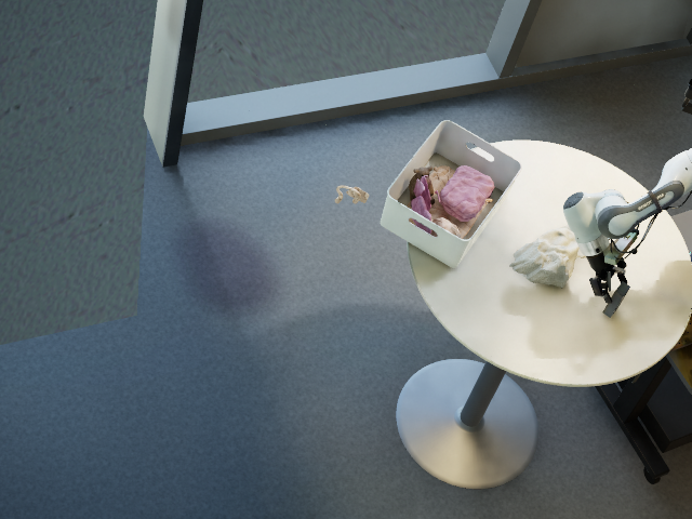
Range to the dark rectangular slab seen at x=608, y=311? 4.52 m
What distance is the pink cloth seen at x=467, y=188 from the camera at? 4.62 m
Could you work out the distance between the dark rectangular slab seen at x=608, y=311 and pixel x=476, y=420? 1.05 m
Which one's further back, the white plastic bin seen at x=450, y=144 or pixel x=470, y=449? Pixel x=470, y=449
